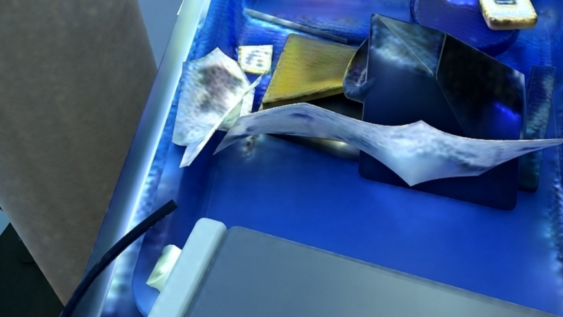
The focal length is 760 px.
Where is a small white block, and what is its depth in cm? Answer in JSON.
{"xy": [495, 12], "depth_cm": 44.2}
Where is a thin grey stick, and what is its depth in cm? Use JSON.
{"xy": [275, 20], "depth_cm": 49.6}
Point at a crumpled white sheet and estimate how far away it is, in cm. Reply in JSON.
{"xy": [217, 88], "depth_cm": 43.1}
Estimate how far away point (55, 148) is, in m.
0.53
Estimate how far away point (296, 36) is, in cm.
46.9
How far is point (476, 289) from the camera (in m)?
0.38
